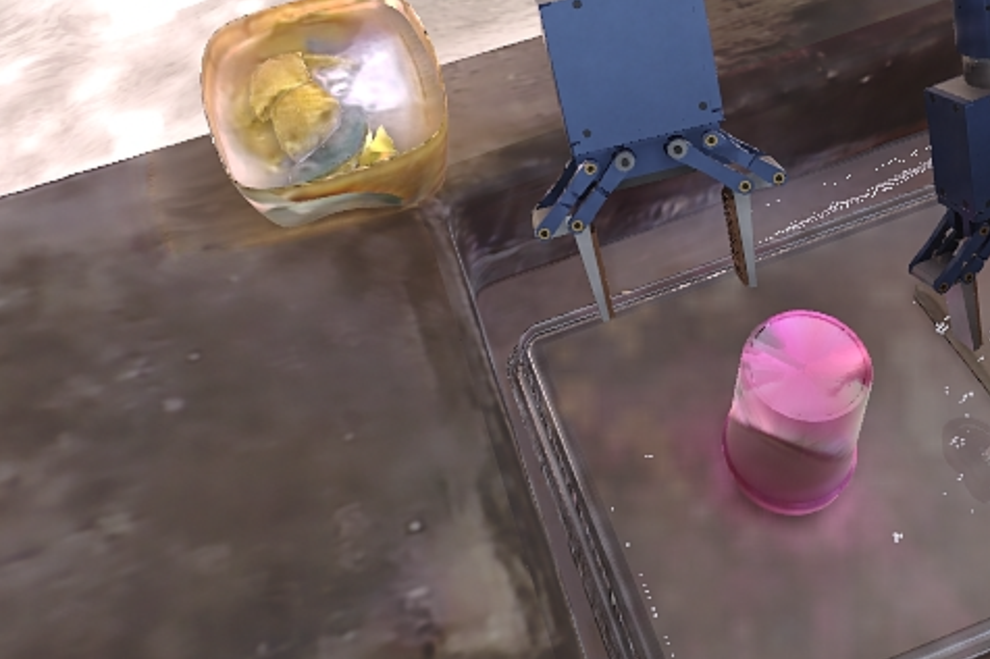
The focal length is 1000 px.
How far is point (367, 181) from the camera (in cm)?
71.2
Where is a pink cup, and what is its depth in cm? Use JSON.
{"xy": [791, 408], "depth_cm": 59.9}
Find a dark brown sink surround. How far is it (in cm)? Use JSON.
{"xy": [481, 198], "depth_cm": 78.5}
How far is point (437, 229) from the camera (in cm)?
75.5
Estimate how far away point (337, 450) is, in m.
0.65
